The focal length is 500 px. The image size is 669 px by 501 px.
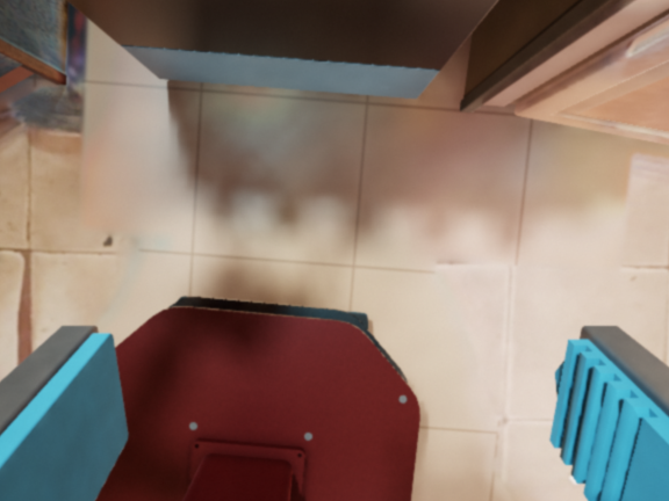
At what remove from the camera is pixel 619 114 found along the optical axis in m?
0.814

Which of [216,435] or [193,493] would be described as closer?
[193,493]

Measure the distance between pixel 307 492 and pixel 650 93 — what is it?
76.0cm

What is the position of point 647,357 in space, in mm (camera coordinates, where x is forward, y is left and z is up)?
(75, -46, -16)

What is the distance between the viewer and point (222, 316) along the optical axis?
0.752 m

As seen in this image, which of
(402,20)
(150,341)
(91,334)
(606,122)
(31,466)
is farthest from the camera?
(606,122)

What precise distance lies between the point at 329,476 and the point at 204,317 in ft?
1.024

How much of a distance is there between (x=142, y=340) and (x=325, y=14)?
0.526 metres

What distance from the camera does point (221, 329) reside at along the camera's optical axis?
753mm

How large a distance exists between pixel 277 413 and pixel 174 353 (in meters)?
0.181

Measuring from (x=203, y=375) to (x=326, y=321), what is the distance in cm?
20.5

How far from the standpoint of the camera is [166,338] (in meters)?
0.752

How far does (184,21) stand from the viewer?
0.678 metres

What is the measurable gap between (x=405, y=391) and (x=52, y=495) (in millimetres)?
743

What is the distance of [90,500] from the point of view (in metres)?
0.073

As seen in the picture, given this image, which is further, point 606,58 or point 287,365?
point 287,365

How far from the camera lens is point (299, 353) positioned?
2.489ft

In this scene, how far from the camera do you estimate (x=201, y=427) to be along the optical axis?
0.762m

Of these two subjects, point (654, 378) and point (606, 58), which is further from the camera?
point (606, 58)

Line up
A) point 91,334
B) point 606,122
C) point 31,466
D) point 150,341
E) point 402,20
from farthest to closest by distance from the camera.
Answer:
point 606,122 → point 150,341 → point 402,20 → point 91,334 → point 31,466

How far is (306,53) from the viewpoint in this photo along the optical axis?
2.559ft

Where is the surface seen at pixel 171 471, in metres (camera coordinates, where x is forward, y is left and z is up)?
(0.765, 0.253, -0.343)

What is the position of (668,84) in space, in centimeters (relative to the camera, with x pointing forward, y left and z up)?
(65.8, -42.5, 21.2)
